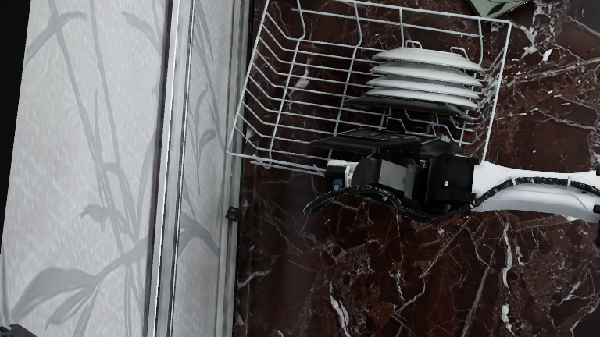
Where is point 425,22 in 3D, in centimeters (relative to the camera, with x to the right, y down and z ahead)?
(23.4, -27.3, 247.6)

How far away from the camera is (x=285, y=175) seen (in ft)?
7.918

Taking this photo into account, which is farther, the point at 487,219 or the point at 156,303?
the point at 487,219

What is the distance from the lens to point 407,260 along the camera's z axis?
2313 millimetres

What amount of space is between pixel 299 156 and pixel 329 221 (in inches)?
5.49

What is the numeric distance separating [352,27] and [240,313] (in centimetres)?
58.2

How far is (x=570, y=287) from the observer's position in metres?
2.243

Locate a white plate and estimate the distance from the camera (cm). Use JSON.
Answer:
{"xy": [437, 72], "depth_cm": 224.8}

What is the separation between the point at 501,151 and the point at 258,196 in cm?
44.2

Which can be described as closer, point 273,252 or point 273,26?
point 273,252

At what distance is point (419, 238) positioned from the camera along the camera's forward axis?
2324 mm

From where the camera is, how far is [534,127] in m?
2.360

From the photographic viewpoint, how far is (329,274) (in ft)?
7.642

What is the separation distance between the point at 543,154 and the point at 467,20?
30.3 cm

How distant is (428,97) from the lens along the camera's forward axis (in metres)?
2.217

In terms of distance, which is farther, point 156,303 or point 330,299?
point 330,299

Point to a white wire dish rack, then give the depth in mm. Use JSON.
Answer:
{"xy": [298, 1], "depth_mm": 2428}

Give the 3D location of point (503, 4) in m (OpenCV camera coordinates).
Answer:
(0.374, -0.302, 2.443)

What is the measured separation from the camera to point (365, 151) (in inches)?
82.29
